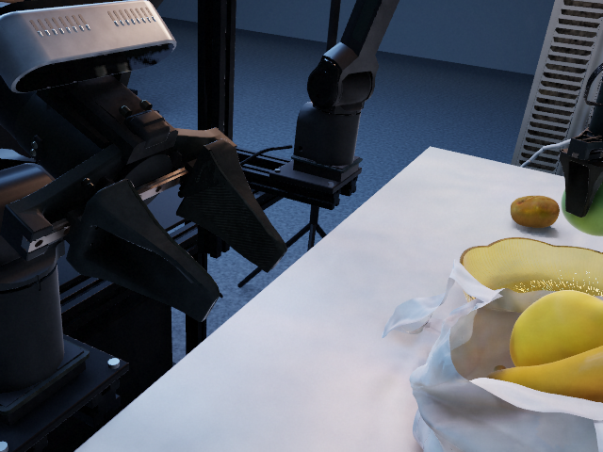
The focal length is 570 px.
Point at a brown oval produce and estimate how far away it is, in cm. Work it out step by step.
Location: (536, 215)
Edges: (535, 195), (535, 227)
Span in pixels = 227 - 195 = 32 px
Physical span: about 4.6 cm
Depth = focal length * physical span / span in pixels = 570 * 4.6 / 32 = 81.9 cm
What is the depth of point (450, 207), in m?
0.880
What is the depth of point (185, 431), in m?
0.435
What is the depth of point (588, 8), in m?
1.148
